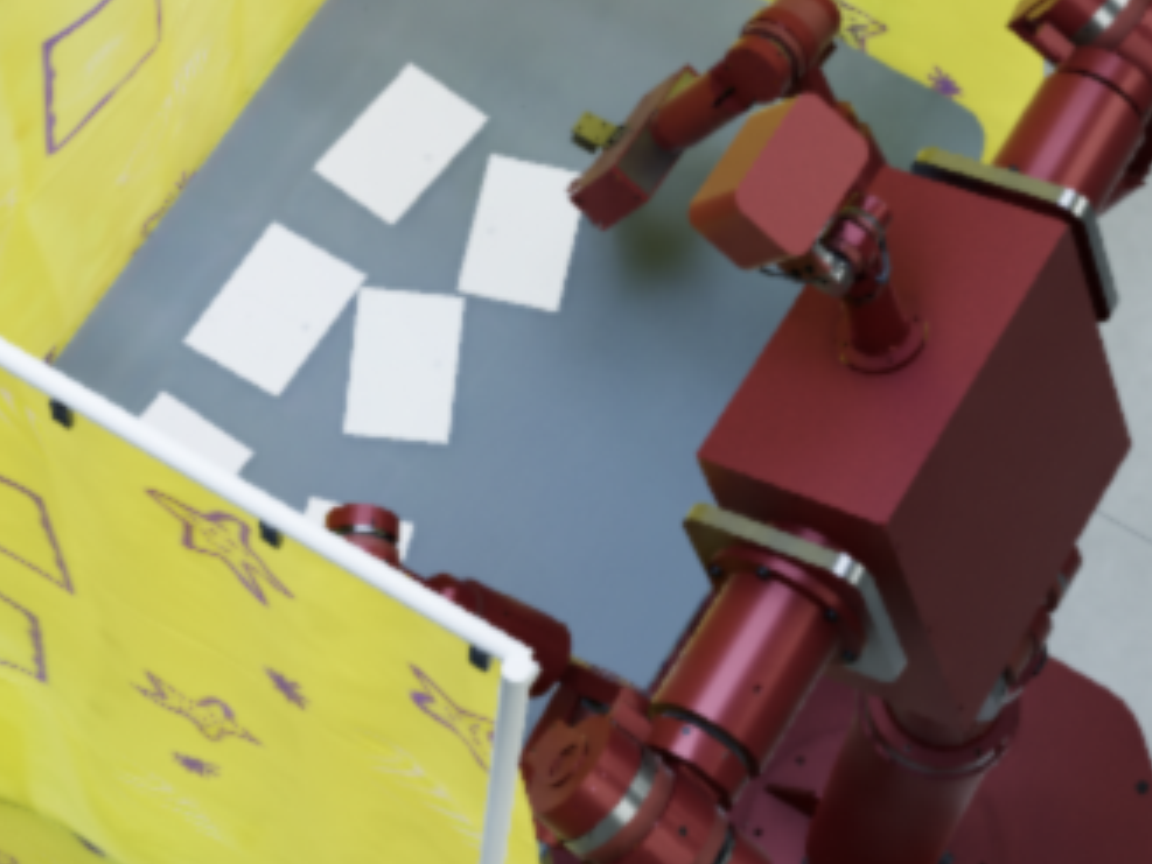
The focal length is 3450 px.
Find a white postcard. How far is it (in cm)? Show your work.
Position in the image: (537, 253)
Edges: (473, 221), (574, 244)
Size in the image = sqrt((574 - 473)^2 + (244 - 221)^2) = 104 px
Real size ≈ 9.4 cm
Depth = focal length * real size / size in the image = 3450 * 9.4 / 104 = 311.8 cm
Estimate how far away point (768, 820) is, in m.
3.435
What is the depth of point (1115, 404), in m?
2.732
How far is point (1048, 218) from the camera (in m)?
2.567
